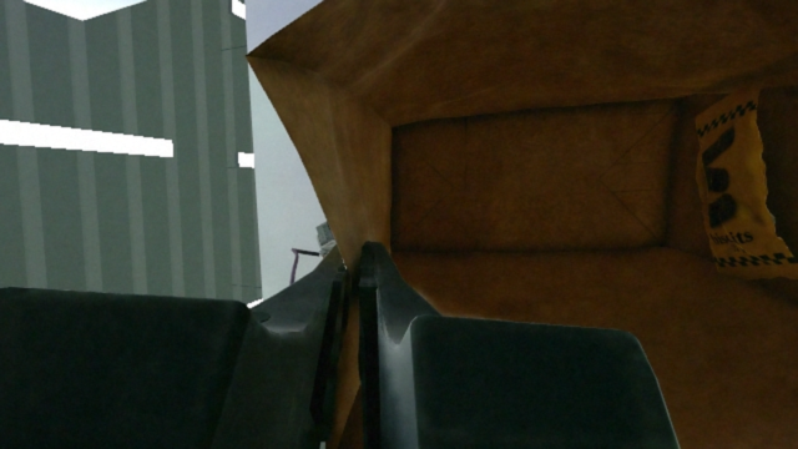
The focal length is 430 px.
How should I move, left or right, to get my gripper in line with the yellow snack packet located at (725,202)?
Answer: right
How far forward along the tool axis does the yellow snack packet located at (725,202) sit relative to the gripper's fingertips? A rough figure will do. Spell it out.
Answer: nine centimetres
